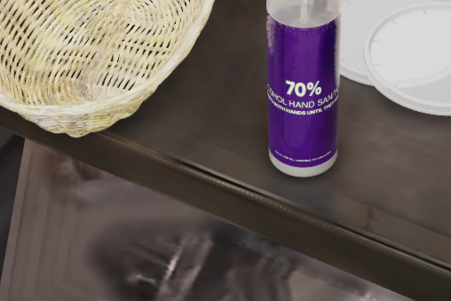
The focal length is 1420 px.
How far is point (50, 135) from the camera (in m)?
1.01
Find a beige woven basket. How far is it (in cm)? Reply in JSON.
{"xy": [108, 109], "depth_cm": 94.4}
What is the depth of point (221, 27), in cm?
108.0
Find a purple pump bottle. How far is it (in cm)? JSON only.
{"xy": [310, 153], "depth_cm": 93.9}
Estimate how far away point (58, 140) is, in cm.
101.2
